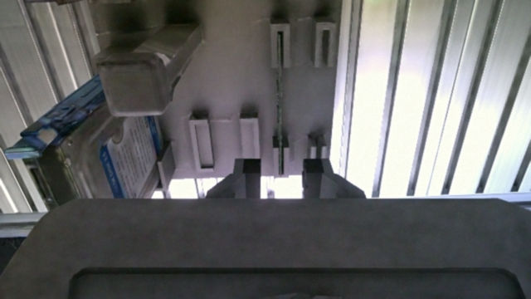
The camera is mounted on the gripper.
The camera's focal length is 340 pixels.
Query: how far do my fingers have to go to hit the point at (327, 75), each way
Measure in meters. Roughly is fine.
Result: Looks like 0.05 m right, 0.01 m up and 0.14 m forward.
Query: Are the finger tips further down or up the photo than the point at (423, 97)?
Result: The finger tips are further down in the photo.
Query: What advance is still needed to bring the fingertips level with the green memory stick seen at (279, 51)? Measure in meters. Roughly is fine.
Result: Approx. 0.11 m.
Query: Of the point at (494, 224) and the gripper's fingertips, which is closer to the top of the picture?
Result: The gripper's fingertips are nearer the top of the picture than the point at (494, 224).
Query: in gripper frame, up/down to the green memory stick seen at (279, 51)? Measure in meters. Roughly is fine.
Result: About 0.04 m up.
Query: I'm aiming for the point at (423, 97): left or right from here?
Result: I'm going with right.
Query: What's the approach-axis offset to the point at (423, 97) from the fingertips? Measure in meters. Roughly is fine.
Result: The point at (423, 97): 0.15 m.
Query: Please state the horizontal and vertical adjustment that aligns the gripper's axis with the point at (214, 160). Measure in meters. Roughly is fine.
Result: The sideways and vertical offset from the gripper's axis to the point at (214, 160) is 0.06 m left and 0.08 m down.
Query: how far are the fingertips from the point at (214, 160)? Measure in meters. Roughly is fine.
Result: 0.17 m.
